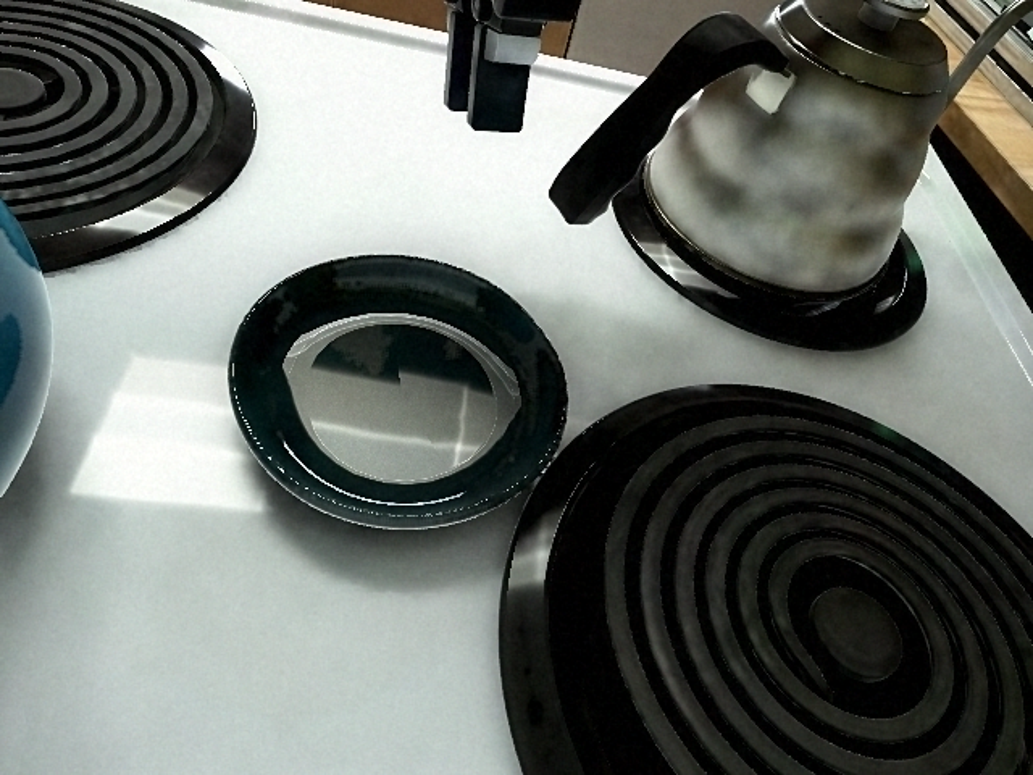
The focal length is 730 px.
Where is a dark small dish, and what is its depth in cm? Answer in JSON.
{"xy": [399, 378], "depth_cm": 29.8}
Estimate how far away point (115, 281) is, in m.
0.306
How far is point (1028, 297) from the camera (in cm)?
64.3
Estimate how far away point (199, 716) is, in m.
0.211
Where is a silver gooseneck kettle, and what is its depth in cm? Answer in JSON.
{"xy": [754, 162], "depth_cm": 34.6}
